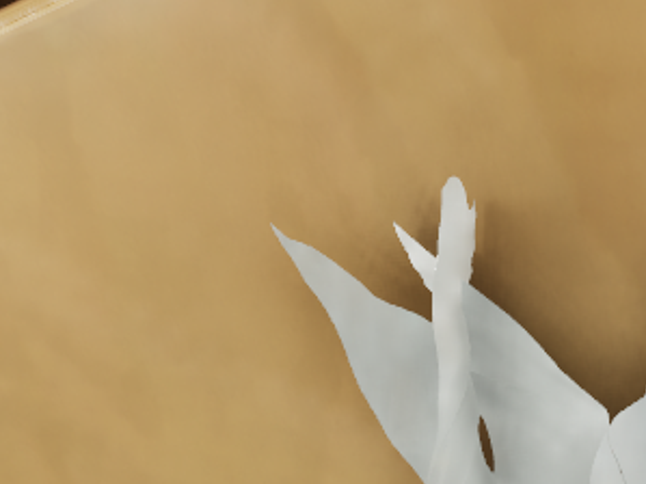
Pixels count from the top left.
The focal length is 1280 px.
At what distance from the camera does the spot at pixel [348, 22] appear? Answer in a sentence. The distance from the camera to the spot at pixel [348, 22] is 22.1 centimeters.
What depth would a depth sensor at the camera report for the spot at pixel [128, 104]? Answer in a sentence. Seen from the camera, the spot at pixel [128, 104] lies at a depth of 22.9 centimeters.
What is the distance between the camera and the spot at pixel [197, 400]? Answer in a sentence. From the viewpoint of this photo, the spot at pixel [197, 400] is 24.5 centimeters away.
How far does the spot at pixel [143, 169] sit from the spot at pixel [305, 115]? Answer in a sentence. The distance separating the spot at pixel [305, 115] and the spot at pixel [143, 169] is roughly 3.1 centimeters.
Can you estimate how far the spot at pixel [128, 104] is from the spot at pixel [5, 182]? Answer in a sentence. As the crow flies, the spot at pixel [5, 182] to the spot at pixel [128, 104] is 2.7 centimeters.
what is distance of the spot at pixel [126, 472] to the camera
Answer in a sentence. Looking through the camera, the spot at pixel [126, 472] is about 25.1 centimeters away.
